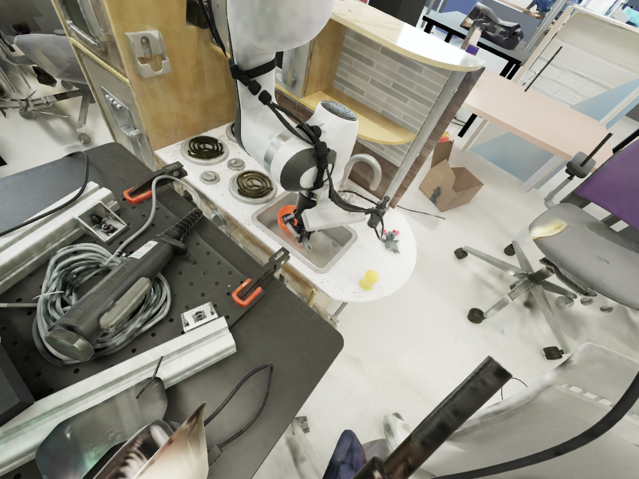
Q1. From the camera's point of view, is the open cardboard box at column 439, row 178 more than 270 cm away? (yes/no)
A1. no

Q2. From the camera's point of view, is the black handheld controller at column 65, row 331 more than 16 cm away? (yes/no)
A2. yes

Q3. From the camera's point of view, is the swivel chair at column 595, row 254 more than 200 cm away? (yes/no)
A3. no

Q4. From the camera's point of view, is the curved shell at column 114, row 423 more than 12 cm away? (yes/no)
A4. yes

Q5. From the camera's point of view, is the point at column 414, row 446 more than 45 cm away? (yes/no)
A5. no

Q6. From the camera's point of view, is the point at column 306, row 104 more than 30 cm away? (yes/no)
A6. yes

Q7. Find the depth of the point at column 89, row 224.
A7. 40 cm

